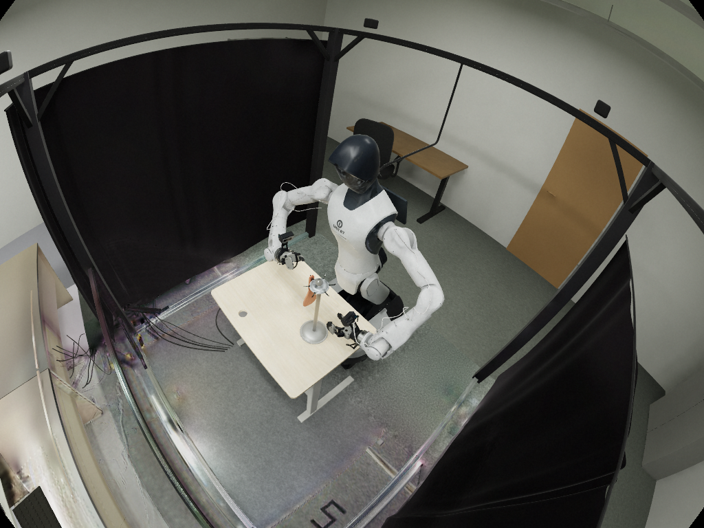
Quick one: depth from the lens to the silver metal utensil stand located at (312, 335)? 4.9 feet.
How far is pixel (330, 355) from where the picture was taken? 4.7 feet.
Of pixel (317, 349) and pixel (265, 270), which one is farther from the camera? Pixel (265, 270).
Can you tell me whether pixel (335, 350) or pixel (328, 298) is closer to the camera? Pixel (335, 350).
